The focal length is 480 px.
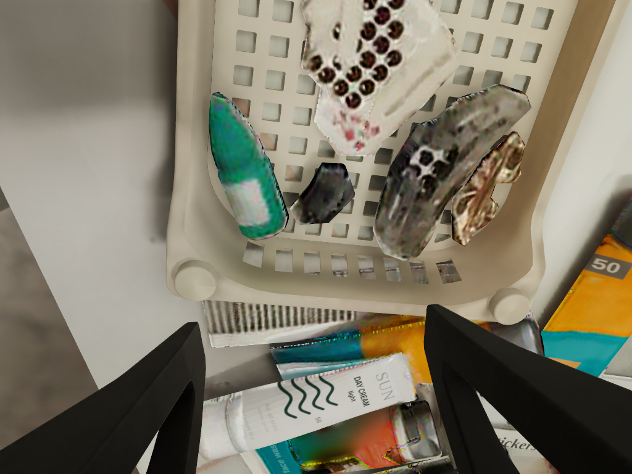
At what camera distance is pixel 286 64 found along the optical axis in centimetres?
20.9

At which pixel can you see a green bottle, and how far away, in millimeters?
(261, 214), 216 millimeters

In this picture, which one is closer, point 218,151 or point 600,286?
point 218,151

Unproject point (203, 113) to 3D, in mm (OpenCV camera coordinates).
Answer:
(-49, -55, 210)

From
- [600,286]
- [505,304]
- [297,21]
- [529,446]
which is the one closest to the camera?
[297,21]

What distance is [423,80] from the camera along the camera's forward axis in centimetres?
21.6

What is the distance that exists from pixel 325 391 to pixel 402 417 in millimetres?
67

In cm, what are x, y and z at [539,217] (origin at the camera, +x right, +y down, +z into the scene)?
(11.1, -1.0, 23.6)

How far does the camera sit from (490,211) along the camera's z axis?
0.788 ft

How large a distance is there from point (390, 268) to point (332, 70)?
112mm

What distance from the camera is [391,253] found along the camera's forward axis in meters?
0.23

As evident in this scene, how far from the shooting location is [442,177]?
21.6 cm

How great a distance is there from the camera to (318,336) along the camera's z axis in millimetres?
280

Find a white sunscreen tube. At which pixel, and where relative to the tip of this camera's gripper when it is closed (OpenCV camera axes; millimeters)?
[255, 418], offset (-33, 77, 144)

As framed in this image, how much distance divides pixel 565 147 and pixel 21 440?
231 millimetres

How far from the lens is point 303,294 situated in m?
0.23

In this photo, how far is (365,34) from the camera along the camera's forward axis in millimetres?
205

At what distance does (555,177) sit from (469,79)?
0.205 ft

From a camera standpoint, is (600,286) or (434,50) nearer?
(434,50)
